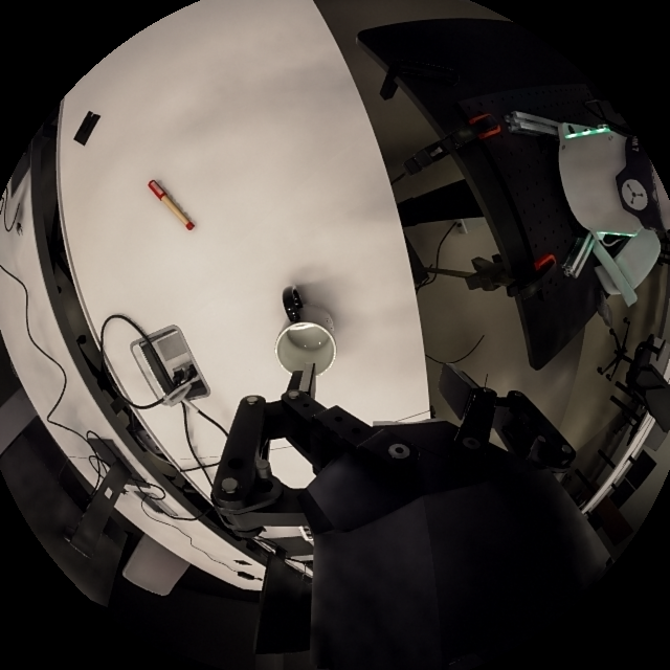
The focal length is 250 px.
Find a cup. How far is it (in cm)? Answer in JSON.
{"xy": [313, 345], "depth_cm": 41.9}
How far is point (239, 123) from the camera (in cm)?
27.8
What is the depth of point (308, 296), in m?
0.394
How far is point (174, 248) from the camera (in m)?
0.346
